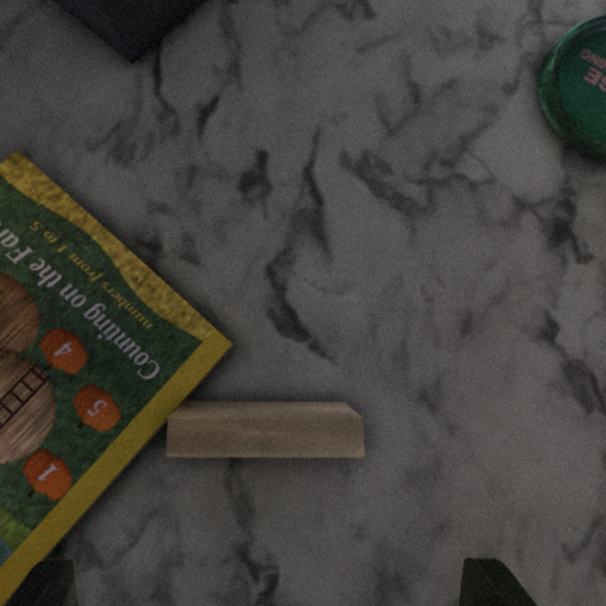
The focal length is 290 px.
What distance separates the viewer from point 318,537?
137mm

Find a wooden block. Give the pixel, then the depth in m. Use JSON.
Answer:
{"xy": [263, 424], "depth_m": 0.113}

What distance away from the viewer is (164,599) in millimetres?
124

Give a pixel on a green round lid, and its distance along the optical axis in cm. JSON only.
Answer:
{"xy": [578, 92], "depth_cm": 17.5}

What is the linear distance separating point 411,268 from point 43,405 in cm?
18.1

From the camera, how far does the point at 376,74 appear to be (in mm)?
163

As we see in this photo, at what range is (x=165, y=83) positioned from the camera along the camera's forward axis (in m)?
0.14

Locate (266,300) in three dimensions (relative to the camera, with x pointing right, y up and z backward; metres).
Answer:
(-0.020, 0.002, -0.142)

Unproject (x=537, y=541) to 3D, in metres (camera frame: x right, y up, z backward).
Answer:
(0.100, -0.104, -0.153)

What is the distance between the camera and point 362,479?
14.3 cm

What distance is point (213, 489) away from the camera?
0.13 m

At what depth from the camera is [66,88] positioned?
5.26 inches

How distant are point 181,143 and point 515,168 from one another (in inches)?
7.01

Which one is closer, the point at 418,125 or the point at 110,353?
the point at 110,353

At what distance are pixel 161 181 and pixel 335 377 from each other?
132mm

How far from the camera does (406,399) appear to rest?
5.88 inches

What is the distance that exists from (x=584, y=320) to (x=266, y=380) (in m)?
0.16

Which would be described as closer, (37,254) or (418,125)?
(37,254)

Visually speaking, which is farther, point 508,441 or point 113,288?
point 508,441
